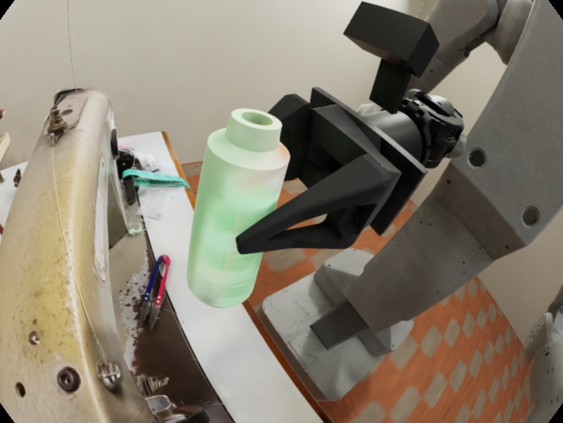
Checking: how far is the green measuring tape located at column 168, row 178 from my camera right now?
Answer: 43.0 centimeters
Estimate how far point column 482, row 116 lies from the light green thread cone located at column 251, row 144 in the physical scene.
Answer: 33.8 centimeters
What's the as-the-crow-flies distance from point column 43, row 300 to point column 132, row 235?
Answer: 30.2 centimeters
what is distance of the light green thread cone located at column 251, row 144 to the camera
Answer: 9.1 centimeters
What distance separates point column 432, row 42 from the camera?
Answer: 7.6 centimeters
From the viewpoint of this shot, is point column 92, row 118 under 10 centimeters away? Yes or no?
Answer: no
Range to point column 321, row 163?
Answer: 18.9 centimeters
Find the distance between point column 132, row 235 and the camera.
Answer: 34.1 centimeters
